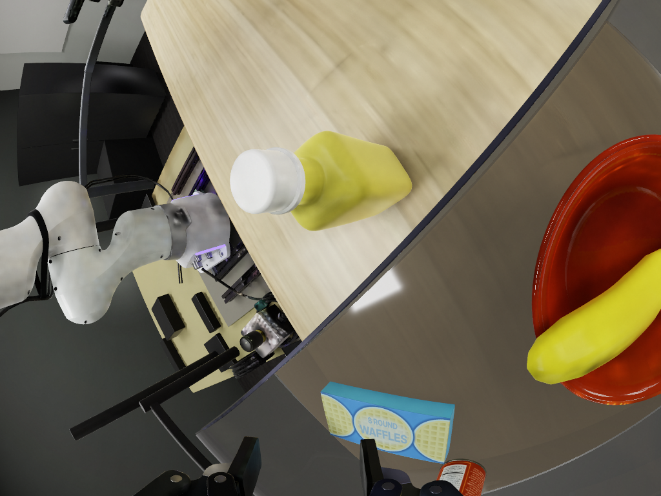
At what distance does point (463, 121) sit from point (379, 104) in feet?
0.214

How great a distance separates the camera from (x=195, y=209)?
567 mm

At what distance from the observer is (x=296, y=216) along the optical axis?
0.492 ft

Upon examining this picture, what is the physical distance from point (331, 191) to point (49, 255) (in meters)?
0.498

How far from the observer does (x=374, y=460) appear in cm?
11.1

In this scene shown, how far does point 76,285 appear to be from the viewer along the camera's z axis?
34.3cm

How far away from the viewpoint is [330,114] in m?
0.229

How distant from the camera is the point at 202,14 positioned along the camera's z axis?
28.5cm

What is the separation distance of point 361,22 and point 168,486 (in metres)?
0.317

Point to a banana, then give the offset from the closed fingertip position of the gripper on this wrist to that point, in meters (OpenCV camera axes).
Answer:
(578, 347), offset (0.129, -0.064, -0.037)

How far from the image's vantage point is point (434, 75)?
17.7cm

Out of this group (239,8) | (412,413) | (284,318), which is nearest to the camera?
(412,413)

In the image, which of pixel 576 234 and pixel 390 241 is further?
pixel 390 241

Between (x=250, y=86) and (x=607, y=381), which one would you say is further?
(x=250, y=86)

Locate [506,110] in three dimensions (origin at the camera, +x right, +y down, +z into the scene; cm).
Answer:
(11.9, -9.3, 15.8)

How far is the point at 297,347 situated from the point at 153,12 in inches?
24.45

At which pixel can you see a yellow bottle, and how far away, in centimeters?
[366, 181], 13.7 centimeters

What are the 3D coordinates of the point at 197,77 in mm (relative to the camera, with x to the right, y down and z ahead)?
(-172, -221, 310)

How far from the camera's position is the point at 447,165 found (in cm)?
19.0
